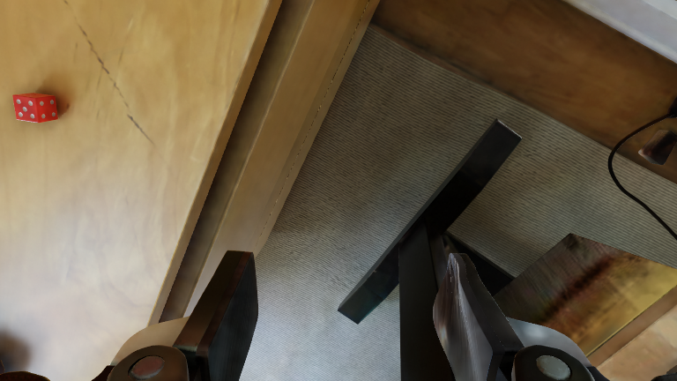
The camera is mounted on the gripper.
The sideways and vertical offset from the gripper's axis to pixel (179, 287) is 5.3 in to the left and 5.0 in down.
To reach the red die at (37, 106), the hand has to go left.
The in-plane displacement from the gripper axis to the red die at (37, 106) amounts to 6.8 in to the left and 1.1 in up.
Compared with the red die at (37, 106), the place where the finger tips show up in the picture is lower.
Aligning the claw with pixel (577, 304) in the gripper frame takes 8.2 in to the right and 6.0 in down.
